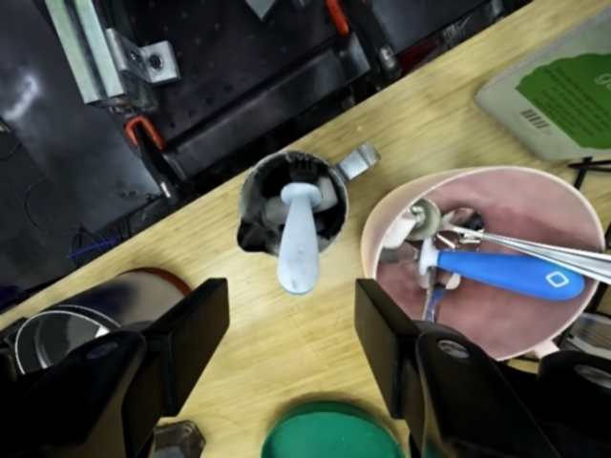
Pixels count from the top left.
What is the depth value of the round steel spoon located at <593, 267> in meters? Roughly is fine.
0.11 metres

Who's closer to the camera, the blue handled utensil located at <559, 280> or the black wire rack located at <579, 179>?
the blue handled utensil

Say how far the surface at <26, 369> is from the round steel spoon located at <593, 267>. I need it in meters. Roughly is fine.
0.42 metres

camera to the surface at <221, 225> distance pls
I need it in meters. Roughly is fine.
0.22 metres

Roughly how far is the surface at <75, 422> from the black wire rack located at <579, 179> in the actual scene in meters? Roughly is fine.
0.32 metres

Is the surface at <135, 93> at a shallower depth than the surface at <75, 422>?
nope

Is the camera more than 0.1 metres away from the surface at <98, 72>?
yep

